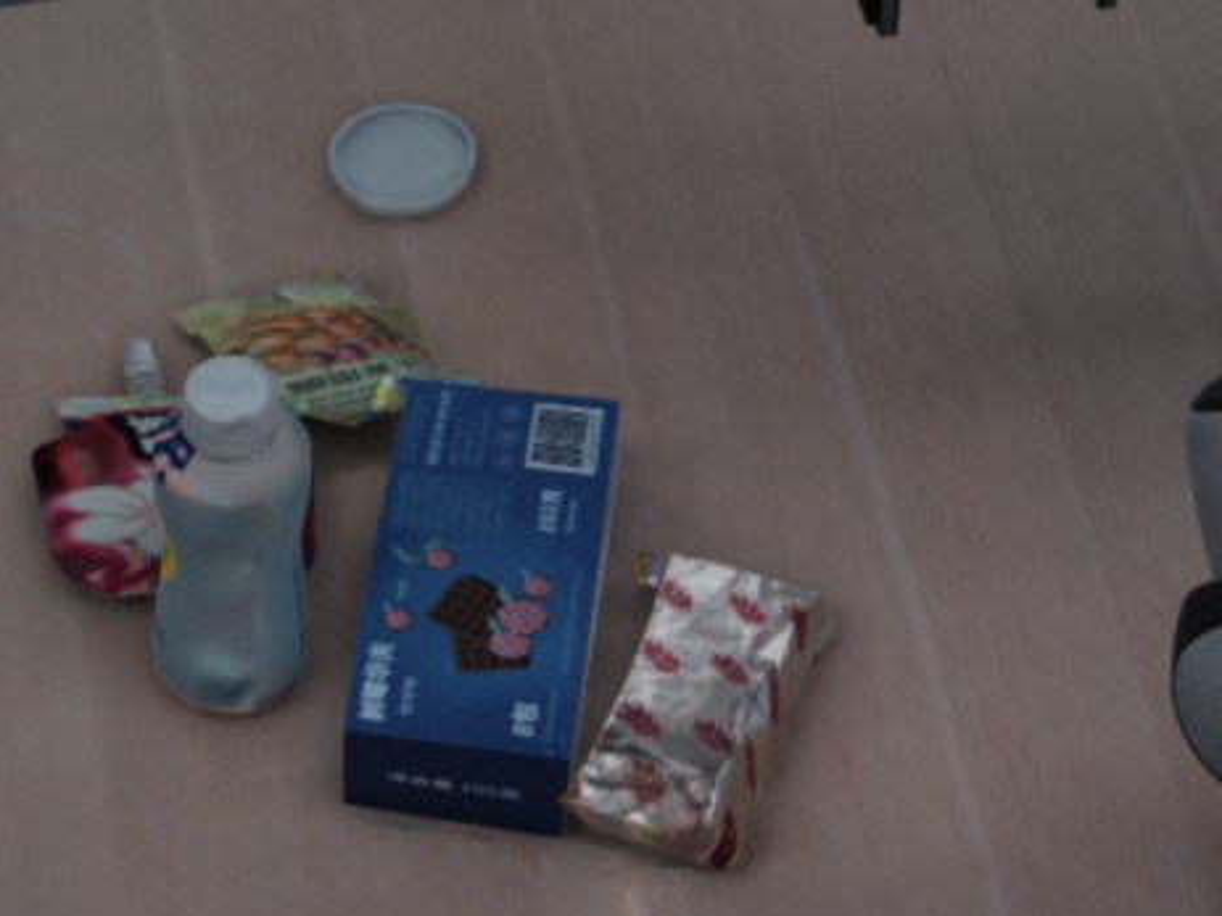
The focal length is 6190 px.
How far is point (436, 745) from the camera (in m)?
2.626
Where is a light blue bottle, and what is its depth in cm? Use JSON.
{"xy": [209, 603], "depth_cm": 265.3}
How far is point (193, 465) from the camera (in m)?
2.605
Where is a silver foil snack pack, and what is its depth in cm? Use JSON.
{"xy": [745, 640], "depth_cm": 268.2}
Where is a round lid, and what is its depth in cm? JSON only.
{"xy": [410, 180], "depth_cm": 292.0}
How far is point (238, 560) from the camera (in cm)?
262.8
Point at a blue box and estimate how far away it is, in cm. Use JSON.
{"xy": [476, 489], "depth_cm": 272.1}
